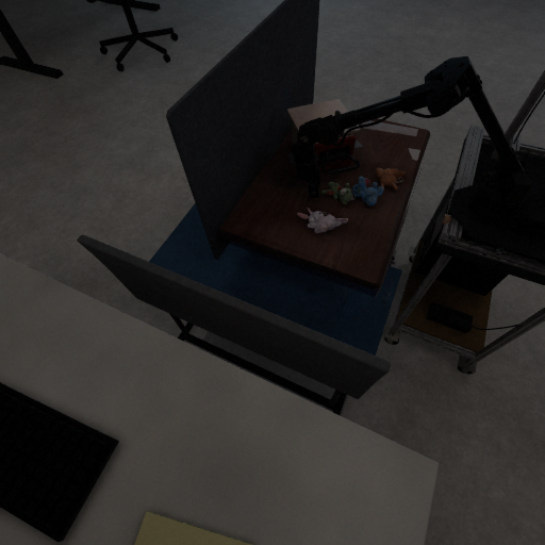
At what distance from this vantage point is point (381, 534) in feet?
1.416

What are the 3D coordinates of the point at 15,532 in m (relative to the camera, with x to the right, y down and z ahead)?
(-0.354, 0.358, 0.449)

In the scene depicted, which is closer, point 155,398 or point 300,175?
point 155,398

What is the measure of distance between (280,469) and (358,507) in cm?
11.5

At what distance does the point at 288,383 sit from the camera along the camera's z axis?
4.044 feet

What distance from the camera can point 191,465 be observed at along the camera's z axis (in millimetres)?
483

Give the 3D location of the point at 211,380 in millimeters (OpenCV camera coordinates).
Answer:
(-103, 181, 548)

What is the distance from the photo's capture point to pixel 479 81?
54.3cm

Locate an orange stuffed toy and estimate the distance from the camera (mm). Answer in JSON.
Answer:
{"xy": [390, 176], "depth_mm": 844}

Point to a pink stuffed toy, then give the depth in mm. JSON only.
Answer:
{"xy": [320, 223], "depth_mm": 771}

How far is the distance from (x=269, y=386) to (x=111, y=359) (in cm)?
28.4

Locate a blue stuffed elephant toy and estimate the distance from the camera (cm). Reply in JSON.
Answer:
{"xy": [373, 195], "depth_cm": 80.7}

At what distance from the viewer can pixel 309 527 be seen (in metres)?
0.439

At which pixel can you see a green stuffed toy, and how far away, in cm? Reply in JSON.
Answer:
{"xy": [344, 198], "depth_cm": 81.2}

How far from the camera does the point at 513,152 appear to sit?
63.3 cm

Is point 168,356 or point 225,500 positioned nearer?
point 225,500

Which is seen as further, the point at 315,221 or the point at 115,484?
the point at 315,221

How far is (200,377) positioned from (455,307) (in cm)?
102.6

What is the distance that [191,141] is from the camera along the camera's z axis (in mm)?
609

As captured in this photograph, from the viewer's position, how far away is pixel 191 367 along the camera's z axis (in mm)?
561

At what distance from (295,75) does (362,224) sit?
0.497 meters
